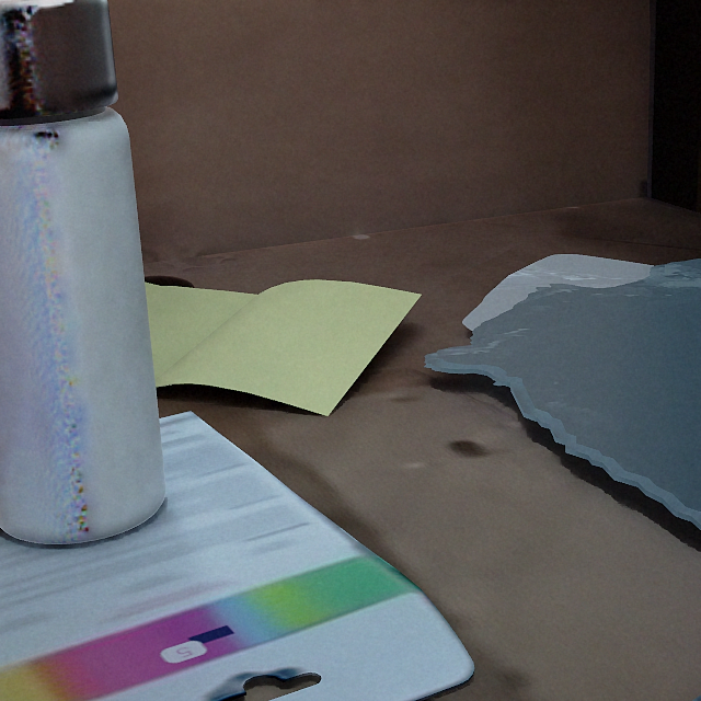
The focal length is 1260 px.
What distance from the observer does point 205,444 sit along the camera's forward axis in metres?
0.535

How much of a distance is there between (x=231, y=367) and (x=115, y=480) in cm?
15.6

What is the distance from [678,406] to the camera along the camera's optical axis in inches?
20.33

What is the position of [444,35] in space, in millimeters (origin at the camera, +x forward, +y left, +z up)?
(875, -65, 218)

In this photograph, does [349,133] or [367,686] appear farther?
[349,133]

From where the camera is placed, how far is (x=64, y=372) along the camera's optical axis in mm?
430

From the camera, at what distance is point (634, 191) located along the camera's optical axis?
3.154ft

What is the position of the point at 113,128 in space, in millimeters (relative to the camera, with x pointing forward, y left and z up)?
(425, 80, 75)

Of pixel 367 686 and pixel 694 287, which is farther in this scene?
pixel 694 287

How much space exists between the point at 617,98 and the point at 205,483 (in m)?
0.558

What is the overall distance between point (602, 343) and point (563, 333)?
24 millimetres

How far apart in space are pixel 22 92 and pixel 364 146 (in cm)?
49.3

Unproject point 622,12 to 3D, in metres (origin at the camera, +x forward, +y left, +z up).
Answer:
(0.917, -0.197, 0.245)

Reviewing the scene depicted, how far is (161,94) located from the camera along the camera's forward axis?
82.0 centimetres

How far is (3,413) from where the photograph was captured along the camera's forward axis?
43.8 cm

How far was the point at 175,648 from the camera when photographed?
0.384 m

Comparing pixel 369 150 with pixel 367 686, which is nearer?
pixel 367 686

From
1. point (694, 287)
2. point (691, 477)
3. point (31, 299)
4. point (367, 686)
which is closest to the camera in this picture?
point (367, 686)

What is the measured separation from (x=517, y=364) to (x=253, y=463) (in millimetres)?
137

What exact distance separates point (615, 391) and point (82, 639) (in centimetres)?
25.3

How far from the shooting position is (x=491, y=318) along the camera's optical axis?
0.667 metres

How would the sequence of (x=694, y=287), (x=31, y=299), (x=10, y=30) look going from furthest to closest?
(x=694, y=287) → (x=31, y=299) → (x=10, y=30)

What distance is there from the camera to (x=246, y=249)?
2.848ft
